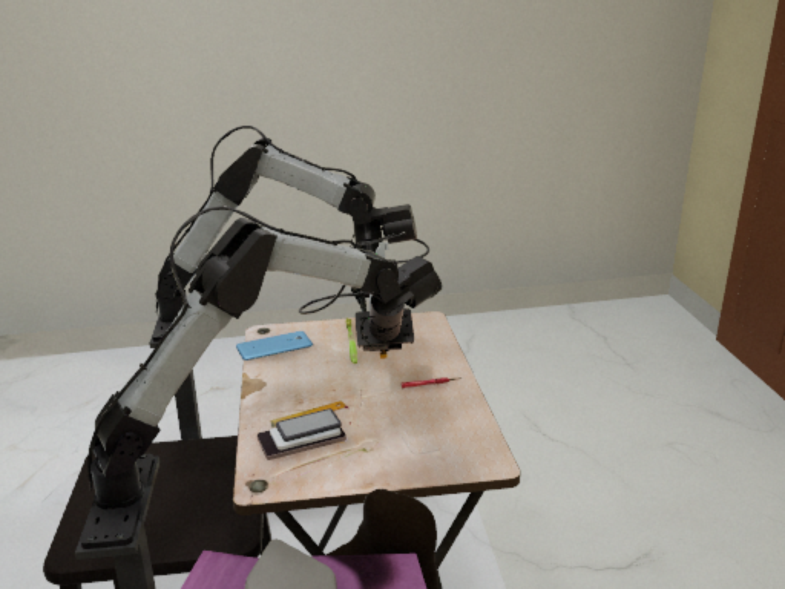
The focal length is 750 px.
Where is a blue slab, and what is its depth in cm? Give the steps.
Pixel: (250, 350)
Opposite edges: (239, 352), (309, 338)
Span in pixels = √((309 − 239)² + (352 − 338)²) = 71 px
Real span ≈ 15.0 cm
Depth = focal length × real span / span in pixels = 750 × 15.0 / 71 = 158.5 cm
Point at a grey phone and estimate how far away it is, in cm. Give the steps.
Pixel: (295, 430)
Opposite edges: (279, 432), (338, 417)
Span in pixels = √((338 − 279)² + (432 − 417)²) = 61 px
Real span ≈ 10.6 cm
Depth = focal length × real span / span in pixels = 750 × 10.6 / 61 = 130.3 cm
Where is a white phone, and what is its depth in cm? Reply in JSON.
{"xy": [284, 447], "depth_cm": 124.9}
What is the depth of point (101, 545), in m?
1.029
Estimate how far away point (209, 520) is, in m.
1.482
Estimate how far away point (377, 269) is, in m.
1.196
